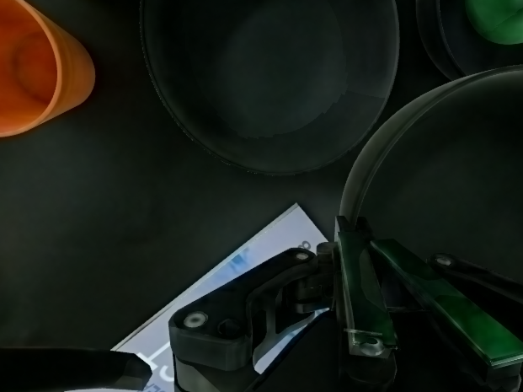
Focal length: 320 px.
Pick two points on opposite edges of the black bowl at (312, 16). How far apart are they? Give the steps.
Physical span ≈ 16.6 cm
Edge pixels: (140, 28), (399, 28)
Span in the image = 399 - 140 = 259 px
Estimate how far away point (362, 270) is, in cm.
9.8
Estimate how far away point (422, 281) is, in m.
0.09
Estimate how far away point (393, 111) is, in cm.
29.9
